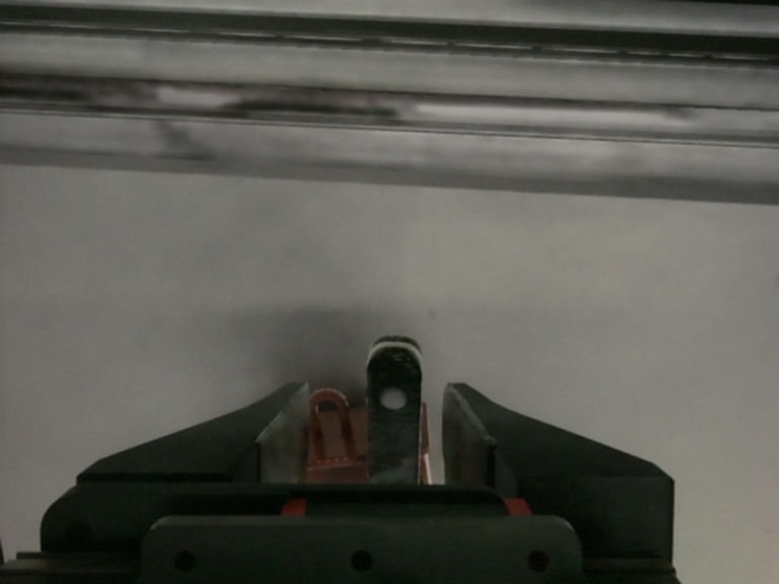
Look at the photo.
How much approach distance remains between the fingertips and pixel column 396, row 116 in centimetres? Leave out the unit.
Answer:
2.9
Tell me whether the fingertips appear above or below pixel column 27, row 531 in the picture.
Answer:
above
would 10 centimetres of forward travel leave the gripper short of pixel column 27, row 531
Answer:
nope
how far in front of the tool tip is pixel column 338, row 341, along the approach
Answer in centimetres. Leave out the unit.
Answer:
2.8
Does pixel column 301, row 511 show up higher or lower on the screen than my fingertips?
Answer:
lower
